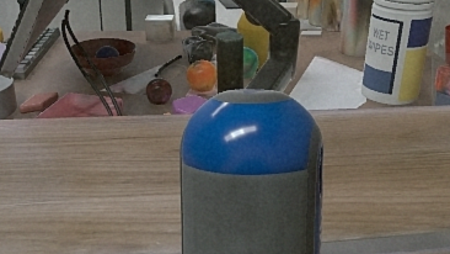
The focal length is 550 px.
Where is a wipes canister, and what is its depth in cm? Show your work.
Location: (401, 35)
Opposite edges: (367, 36), (427, 45)
Apparent span = √((427 − 367)² + (45 − 36)²) = 61 px
Real span ≈ 10.4 cm
Depth = focal length × real span / apparent span = 550 × 10.4 / 61 = 93.8 cm
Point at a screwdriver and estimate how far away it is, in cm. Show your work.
Location: (266, 252)
Opposite edges: (182, 244), (320, 244)
Apparent span = 320 − 182 = 138 px
Real span ≈ 3.1 cm
Depth = focal length × real span / apparent span = 550 × 3.1 / 138 = 12.4 cm
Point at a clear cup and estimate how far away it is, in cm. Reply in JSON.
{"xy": [445, 94], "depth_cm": 92.0}
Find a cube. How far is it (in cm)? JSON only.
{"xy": [164, 28], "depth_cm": 127.2}
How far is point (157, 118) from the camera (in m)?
0.623
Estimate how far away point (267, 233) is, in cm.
11.4
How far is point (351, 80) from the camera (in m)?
1.083
